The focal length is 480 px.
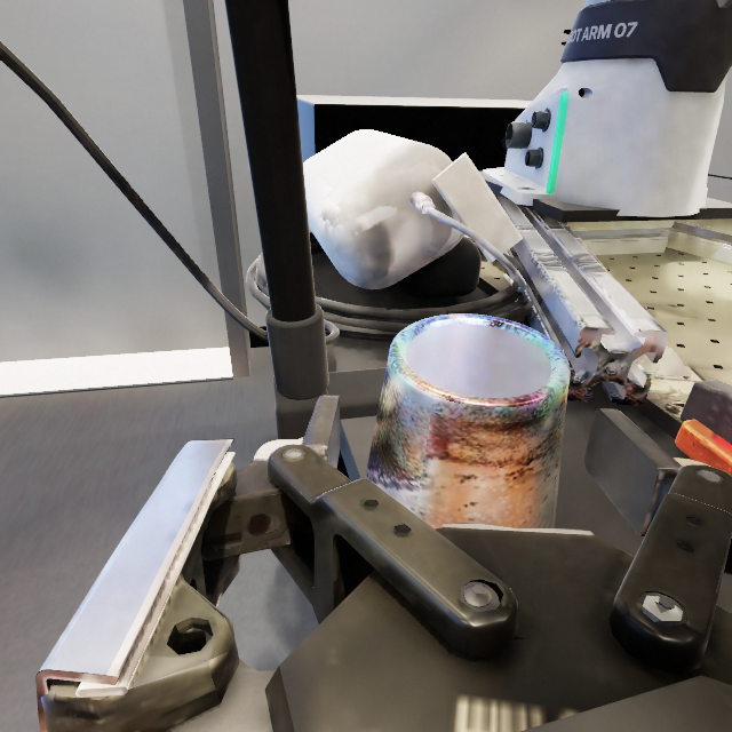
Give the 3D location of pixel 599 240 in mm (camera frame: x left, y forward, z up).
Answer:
(-209, 432, 112)

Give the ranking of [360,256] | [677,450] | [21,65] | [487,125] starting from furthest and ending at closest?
[487,125]
[360,256]
[677,450]
[21,65]

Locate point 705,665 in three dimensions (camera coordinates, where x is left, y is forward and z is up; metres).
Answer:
(-0.047, 0.068, -0.042)

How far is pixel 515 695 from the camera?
0.205ft

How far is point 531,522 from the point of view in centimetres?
13.8

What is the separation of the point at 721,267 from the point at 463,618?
0.472 metres

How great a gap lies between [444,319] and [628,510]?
79mm

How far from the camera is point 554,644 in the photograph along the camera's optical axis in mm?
70

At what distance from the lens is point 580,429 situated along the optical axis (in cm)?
22.6

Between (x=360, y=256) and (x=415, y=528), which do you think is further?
(x=360, y=256)

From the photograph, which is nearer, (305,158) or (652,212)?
(652,212)

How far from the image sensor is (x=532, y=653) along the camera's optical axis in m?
0.068

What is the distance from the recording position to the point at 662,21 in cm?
32.5

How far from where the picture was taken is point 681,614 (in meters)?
0.068

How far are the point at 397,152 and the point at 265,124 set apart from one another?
0.464 feet

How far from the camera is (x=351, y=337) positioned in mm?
294

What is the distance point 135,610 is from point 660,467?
0.118 meters
